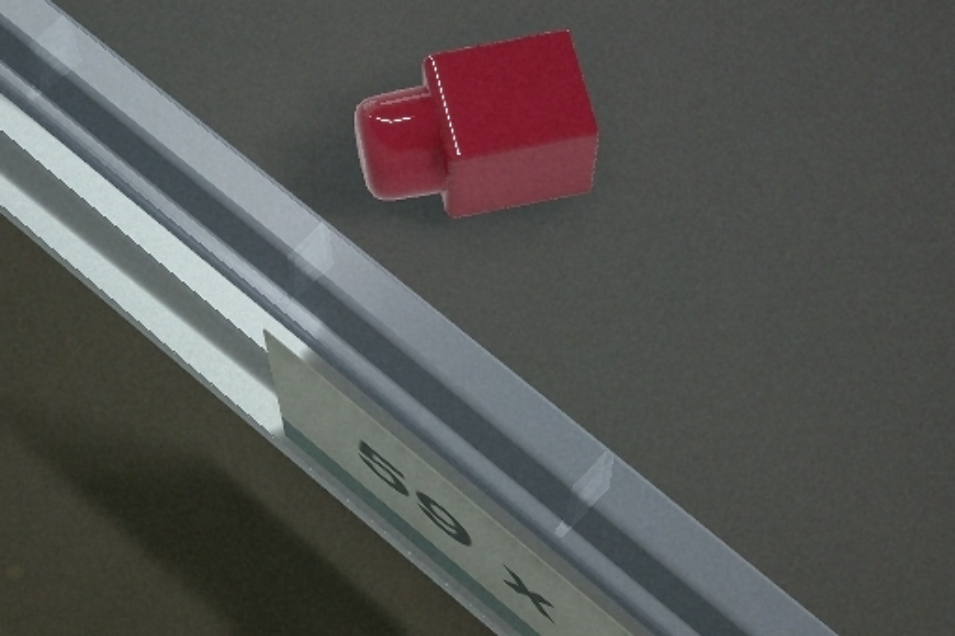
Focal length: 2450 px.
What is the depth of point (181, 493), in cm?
59.8
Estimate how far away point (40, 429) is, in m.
0.607
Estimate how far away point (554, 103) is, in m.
0.605
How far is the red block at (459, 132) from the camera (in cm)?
61.0
